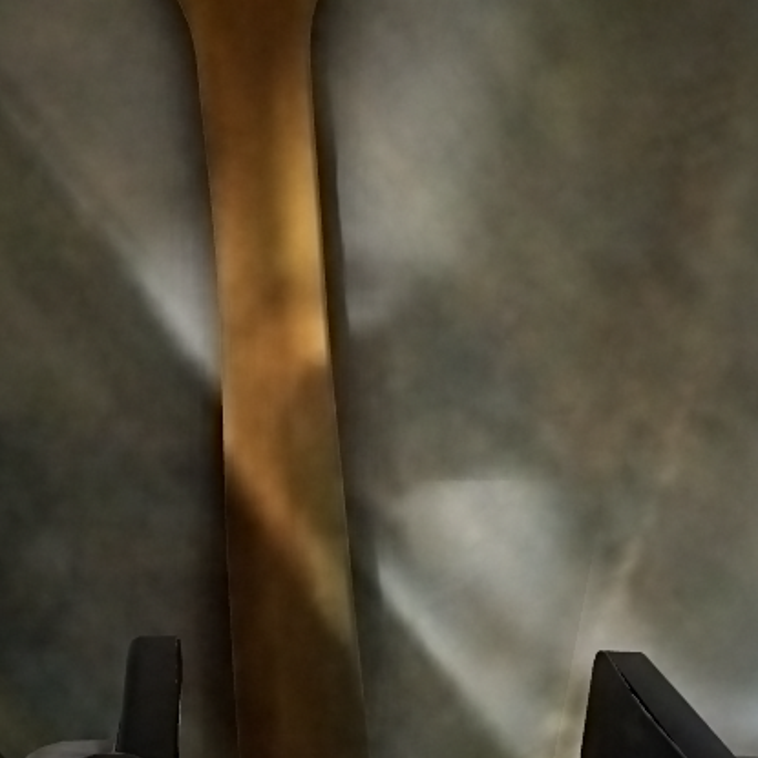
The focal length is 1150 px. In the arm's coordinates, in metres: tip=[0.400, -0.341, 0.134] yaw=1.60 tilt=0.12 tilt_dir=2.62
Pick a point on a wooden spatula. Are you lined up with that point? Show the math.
Wooden spatula: at (271, 134)
Where the gripper would land: (309, 578)
Offset right in the image ≈ -0.011 m
Offset up in the image ≈ 0.088 m
Image right, in the arm's axes = (cos(yaw), sin(yaw)) = (cos(1.60), sin(1.60)) = (-0.029, 1.000)
Image up, in the arm's axes = (-sin(yaw), cos(yaw)) = (-1.000, -0.029)
Move = offset right × image right + offset up × image up = -0.011 × (-0.029, 1.000) + 0.088 × (-1.000, -0.029) = (-0.088, -0.014) m
Target = tip + move = (0.400, -0.341) + (-0.088, -0.014) = (0.312, -0.355) m
Length of the move = √((-0.088)² + (-0.014)²) = 0.089 m
Lined up (within 0.02 m)? 0.089 ≥ 0.02, so no
